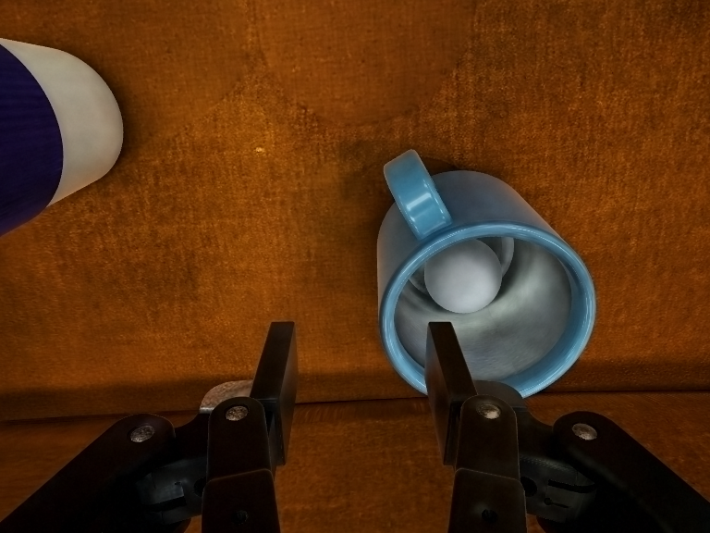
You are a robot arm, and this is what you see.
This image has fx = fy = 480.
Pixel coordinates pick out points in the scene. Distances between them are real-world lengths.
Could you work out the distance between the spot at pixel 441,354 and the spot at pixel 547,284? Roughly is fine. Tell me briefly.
I get 11 cm.
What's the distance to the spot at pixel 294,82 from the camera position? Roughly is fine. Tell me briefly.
23 cm from the camera.
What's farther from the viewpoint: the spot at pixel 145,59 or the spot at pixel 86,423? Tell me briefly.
the spot at pixel 86,423
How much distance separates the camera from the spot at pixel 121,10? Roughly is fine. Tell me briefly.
23 cm.
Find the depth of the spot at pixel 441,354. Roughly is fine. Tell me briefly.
Maybe 13 cm.
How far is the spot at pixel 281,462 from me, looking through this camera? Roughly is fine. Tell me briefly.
The spot at pixel 281,462 sits about 12 cm away.
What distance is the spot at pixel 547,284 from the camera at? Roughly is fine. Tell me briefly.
Around 21 cm.
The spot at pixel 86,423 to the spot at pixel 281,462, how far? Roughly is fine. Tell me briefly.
About 23 cm, straight-line.
